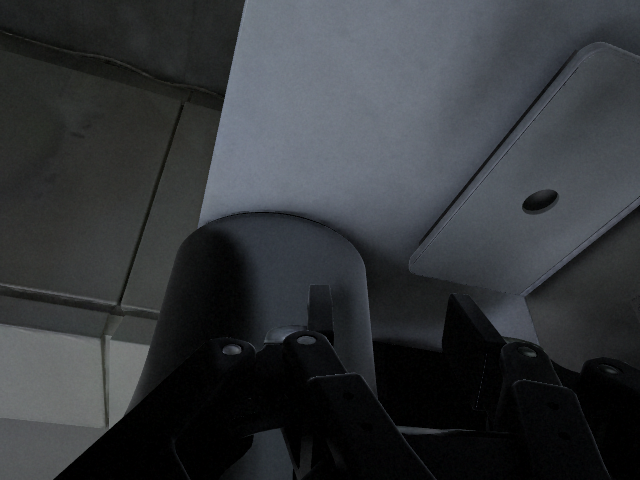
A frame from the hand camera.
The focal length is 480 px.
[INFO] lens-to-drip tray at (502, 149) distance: 25.0 cm
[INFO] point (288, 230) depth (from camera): 30.7 cm
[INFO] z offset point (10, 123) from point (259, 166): 63.9 cm
